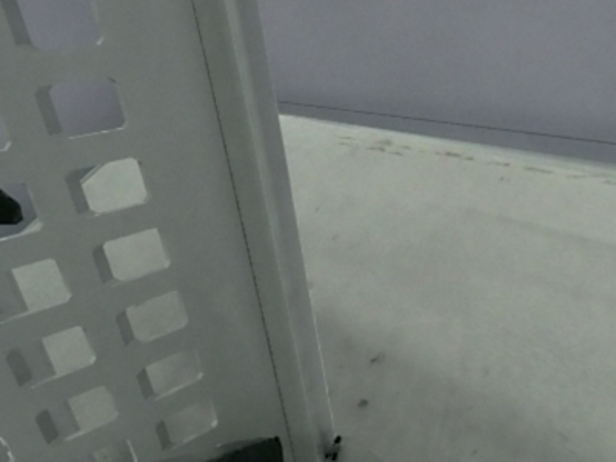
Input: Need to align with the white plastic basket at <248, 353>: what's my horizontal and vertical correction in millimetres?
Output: Left: 10mm and up: 13mm.
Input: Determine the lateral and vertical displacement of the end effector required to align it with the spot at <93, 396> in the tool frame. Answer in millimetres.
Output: Left: 203mm and down: 201mm.
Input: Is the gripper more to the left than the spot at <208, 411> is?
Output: No.
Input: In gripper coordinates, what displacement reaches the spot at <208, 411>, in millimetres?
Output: Left: 98mm, down: 172mm and forward: 183mm.
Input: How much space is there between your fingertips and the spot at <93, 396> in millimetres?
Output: 367mm.
